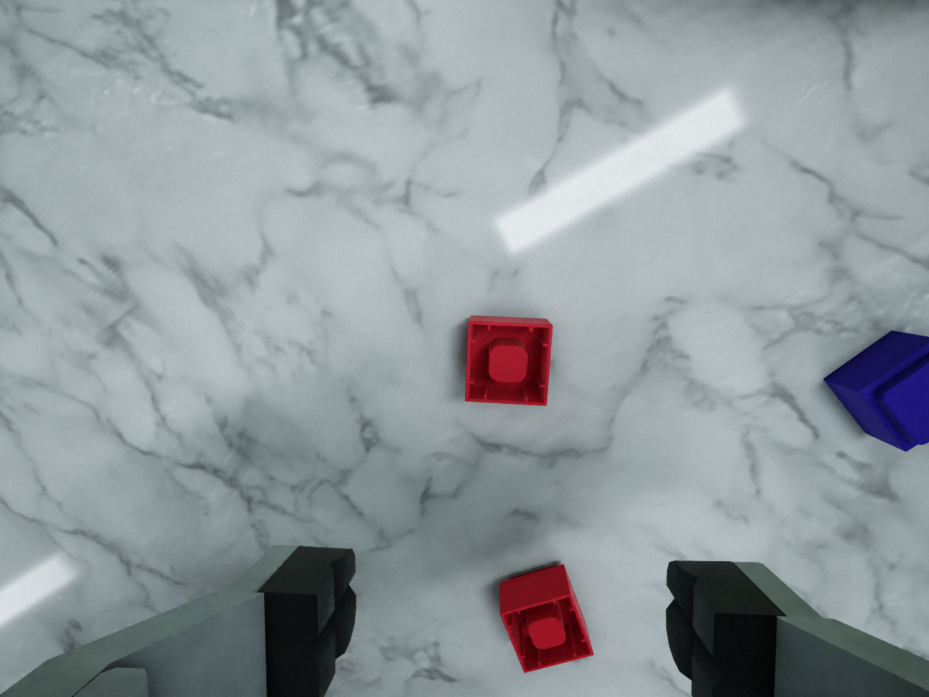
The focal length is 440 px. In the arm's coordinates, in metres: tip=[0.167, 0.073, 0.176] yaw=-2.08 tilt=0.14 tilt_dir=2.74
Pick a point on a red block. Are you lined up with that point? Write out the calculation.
Red block: at (522, 371)
Spot straight below the gripper: (498, 400)
Error right in the image: about 0.009 m
Error up in the image: about 0.019 m
Image right, in the arm's axes = (cos(yaw), sin(yaw)) = (cos(-2.08), sin(-2.08)) = (-0.487, -0.873)
Image up, in the arm's axes = (-sin(yaw), cos(yaw)) = (0.873, -0.487)
Move = error right * image right + error up * image up = 0.009 * (-0.487, -0.873) + 0.019 * (0.873, -0.487) = (0.012, -0.017) m
Goal = tip + move = (0.167, 0.073) + (0.012, -0.017) = (0.179, 0.056) m
Length of the move = sqrt(0.012^2 + (-0.017)^2) = 0.021 m
Lined up (within 0.02 m)? 0.021 >= 0.02, so no
